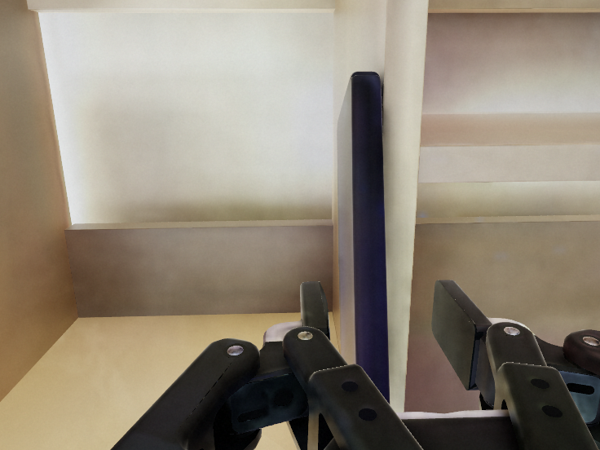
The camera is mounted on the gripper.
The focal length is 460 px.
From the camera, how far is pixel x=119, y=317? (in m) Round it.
Its depth is about 0.47 m.

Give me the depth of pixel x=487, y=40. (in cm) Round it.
Depth: 45 cm.

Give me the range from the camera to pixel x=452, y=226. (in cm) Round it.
Estimated at 45 cm.

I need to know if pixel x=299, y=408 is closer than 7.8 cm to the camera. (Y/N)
N.

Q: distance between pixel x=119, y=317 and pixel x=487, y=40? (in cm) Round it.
About 46 cm, straight-line.

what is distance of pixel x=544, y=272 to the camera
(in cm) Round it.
It's about 47 cm away.

